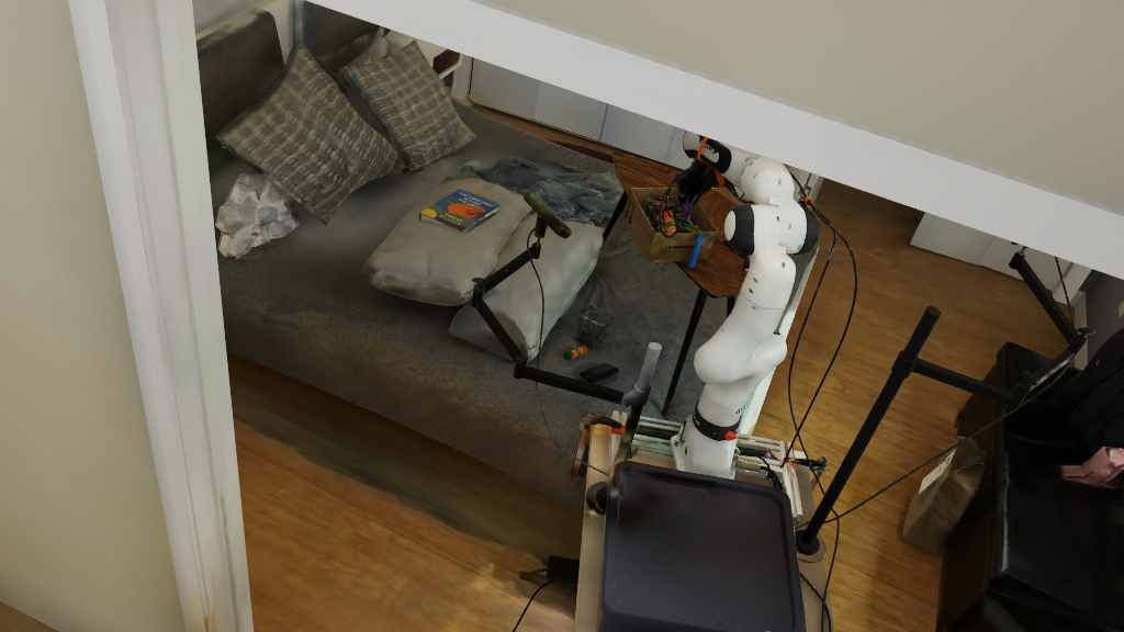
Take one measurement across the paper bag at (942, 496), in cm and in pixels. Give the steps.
Physical span ≈ 43.4 cm
Opposite edges: (913, 545), (976, 443)
Span in pixels = sqrt((976 - 913)^2 + (545 - 443)^2) = 120 px
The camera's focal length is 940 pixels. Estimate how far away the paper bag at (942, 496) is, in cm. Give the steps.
Depth = focal length * physical span / span in pixels = 940 * 43.4 / 120 = 340.0 cm
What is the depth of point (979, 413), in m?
3.660
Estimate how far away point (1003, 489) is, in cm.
306.2
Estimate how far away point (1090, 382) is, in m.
3.268
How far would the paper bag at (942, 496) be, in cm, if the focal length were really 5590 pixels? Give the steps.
Depth = focal length * physical span / span in pixels = 5590 * 43.4 / 120 = 2021.7 cm
